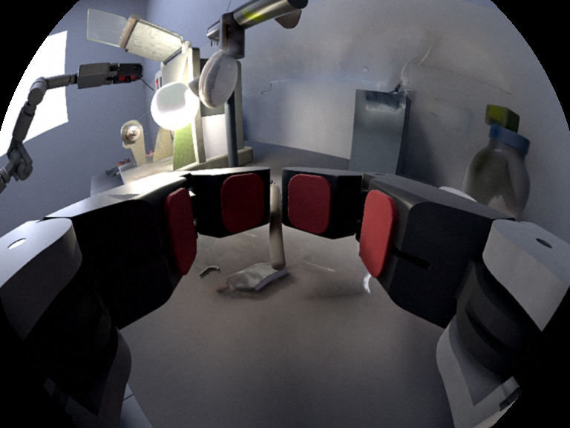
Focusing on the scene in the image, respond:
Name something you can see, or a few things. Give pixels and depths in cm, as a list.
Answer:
- beige rounded stick [275, 241]: 11.7 cm
- blue-grey carton [381, 146]: 37.9 cm
- polishing machine shield [159, 41]: 26.0 cm

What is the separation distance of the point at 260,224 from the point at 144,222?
3.42 inches

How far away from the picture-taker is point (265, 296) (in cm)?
17.4

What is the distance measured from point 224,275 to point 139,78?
88.0 centimetres

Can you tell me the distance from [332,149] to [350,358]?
0.578m

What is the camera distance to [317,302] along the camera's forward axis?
16.9cm

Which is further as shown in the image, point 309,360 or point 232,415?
point 309,360

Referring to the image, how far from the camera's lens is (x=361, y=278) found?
191mm

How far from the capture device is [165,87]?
252 mm

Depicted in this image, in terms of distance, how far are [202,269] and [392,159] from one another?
0.397 meters

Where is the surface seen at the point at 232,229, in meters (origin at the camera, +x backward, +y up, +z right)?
(-0.119, -0.009, -0.031)

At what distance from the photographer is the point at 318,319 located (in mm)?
152

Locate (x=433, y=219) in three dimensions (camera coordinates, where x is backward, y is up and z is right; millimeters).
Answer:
(-50, -2, 45)

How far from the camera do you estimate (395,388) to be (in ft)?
0.301

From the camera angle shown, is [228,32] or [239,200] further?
[228,32]

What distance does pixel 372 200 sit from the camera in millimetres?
81

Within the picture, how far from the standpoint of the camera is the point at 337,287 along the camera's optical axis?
0.183 m
